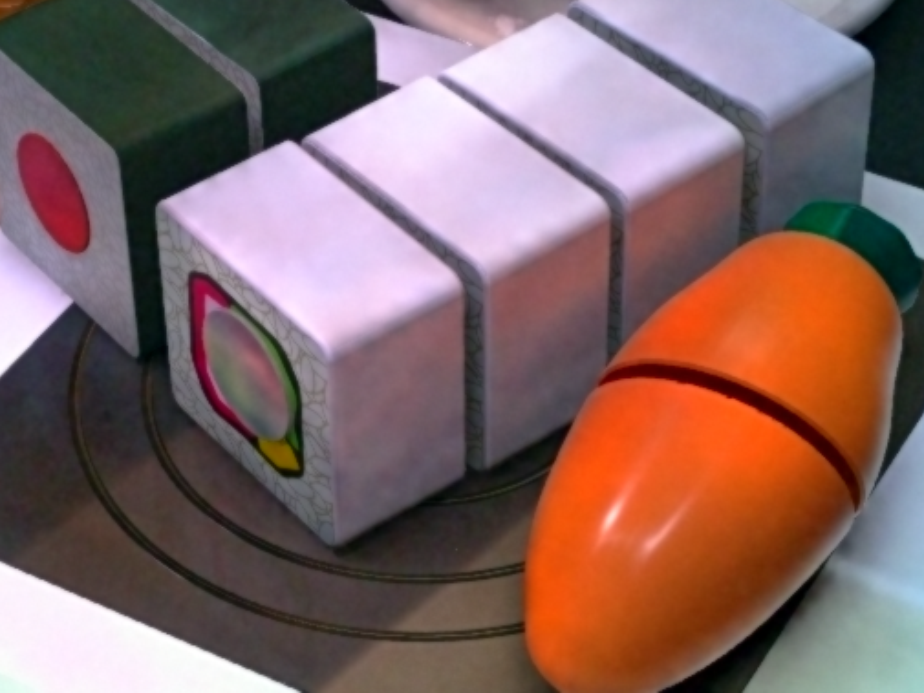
the dark sushi roll at (103, 85) depth estimate ... 405 millimetres
the white sushi roll at (300, 295) est. width ... 53 millimetres
